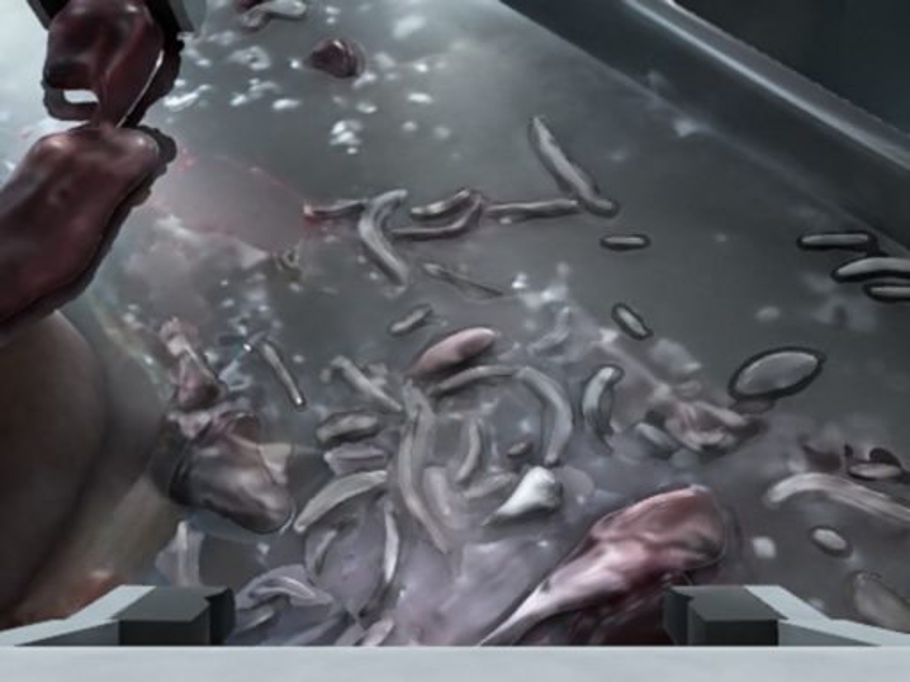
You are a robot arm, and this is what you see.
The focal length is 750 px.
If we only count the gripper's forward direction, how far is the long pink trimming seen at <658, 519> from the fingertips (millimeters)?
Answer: around 225mm
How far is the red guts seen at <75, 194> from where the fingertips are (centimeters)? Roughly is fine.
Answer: around 20cm
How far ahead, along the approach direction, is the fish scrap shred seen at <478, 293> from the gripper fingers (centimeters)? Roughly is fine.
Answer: around 30cm
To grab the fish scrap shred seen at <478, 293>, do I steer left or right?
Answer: right
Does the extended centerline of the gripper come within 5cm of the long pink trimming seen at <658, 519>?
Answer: no
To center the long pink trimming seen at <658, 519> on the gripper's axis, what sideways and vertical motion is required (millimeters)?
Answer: right 90mm and down 27mm
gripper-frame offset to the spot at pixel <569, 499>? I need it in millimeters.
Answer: right 54mm, down 23mm and forward 248mm
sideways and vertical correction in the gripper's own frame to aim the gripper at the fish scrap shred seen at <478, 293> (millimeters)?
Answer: right 14mm and up 79mm
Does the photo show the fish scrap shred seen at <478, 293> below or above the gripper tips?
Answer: above
